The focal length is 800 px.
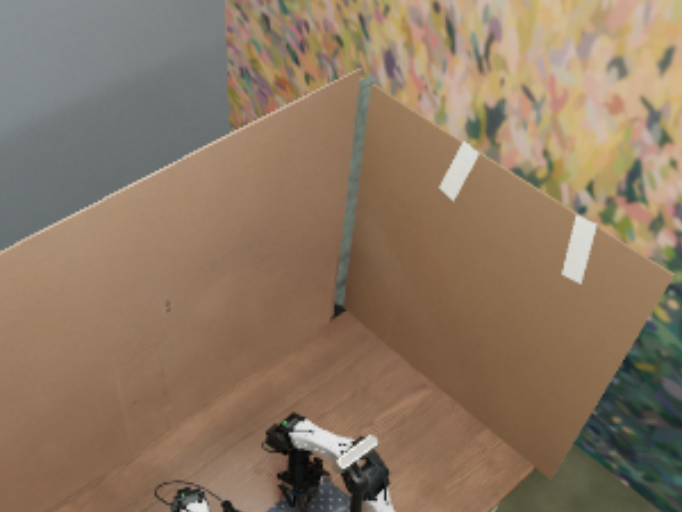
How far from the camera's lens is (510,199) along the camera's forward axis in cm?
192.2

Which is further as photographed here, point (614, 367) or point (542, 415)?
point (542, 415)

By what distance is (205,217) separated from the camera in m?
1.879

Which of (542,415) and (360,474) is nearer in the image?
(360,474)

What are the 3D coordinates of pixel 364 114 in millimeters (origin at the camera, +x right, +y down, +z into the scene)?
(58, -362, 2156)

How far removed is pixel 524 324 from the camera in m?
2.083

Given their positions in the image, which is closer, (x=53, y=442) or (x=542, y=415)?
(x=53, y=442)

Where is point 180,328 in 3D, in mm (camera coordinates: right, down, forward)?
(-421, 190, 2058)

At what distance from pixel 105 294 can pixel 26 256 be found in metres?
0.264

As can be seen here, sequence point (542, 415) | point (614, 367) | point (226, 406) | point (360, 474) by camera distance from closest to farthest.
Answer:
point (360, 474) < point (614, 367) < point (542, 415) < point (226, 406)

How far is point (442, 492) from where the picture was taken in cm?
224.3

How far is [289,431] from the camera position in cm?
192.5

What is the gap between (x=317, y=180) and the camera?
2.127 meters

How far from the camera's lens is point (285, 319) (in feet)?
7.968

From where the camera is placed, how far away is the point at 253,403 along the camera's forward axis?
2.401 m

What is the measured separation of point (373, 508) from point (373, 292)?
2.702 ft

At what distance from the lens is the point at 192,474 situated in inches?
87.10

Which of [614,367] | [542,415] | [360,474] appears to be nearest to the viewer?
[360,474]

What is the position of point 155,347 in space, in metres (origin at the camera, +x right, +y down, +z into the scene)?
(-0.480, 0.235, 2.022)

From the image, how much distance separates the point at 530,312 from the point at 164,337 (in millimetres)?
932

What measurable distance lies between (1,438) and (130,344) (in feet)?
1.241

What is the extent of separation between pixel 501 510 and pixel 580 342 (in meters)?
1.299

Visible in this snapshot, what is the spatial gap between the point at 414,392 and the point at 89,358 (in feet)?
3.470
